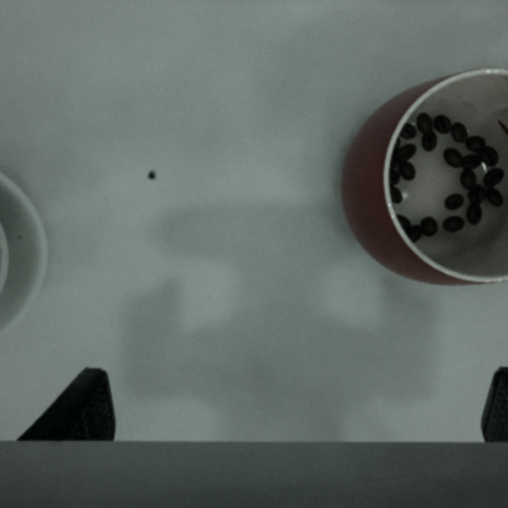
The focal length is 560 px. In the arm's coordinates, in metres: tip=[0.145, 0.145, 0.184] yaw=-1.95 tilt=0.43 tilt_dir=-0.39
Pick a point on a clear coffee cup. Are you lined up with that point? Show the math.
Clear coffee cup: at (23, 255)
Spot straight below the gripper: (281, 303)
Gap right in the image ≈ -0.114 m
Gap up in the image ≈ 0.029 m
Image right, in the arm's axes = (cos(yaw), sin(yaw)) = (cos(-1.95), sin(-1.95)) = (-0.370, -0.929)
Image up, in the arm's axes = (-sin(yaw), cos(yaw)) = (0.929, -0.370)
Move = gap right × image right + gap up × image up = -0.114 × (-0.370, -0.929) + 0.029 × (0.929, -0.370) = (0.069, 0.095) m
Target = tip + move = (0.145, 0.145) + (0.069, 0.095) = (0.214, 0.240) m
Length of the move = √(0.069² + 0.095²) = 0.117 m
Lined up (within 0.02 m)? 0.117 ≥ 0.02, so no
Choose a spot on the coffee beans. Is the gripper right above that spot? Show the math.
Coffee beans: at (467, 179)
Spot straight below the gripper: (281, 303)
Gap right in the image ≈ 0.093 m
Gap up in the image ≈ 0.064 m
Image right, in the arm's axes = (cos(yaw), sin(yaw)) = (cos(-1.95), sin(-1.95)) = (-0.370, -0.929)
Image up, in the arm's axes = (-sin(yaw), cos(yaw)) = (0.929, -0.370)
Move = gap right × image right + gap up × image up = 0.093 × (-0.370, -0.929) + 0.064 × (0.929, -0.370) = (0.025, -0.110) m
Target = tip + move = (0.145, 0.145) + (0.025, -0.110) = (0.170, 0.035) m
Length of the move = √(0.025² + (-0.110)²) = 0.113 m
Lined up (within 0.02 m)? 0.113 ≥ 0.02, so no
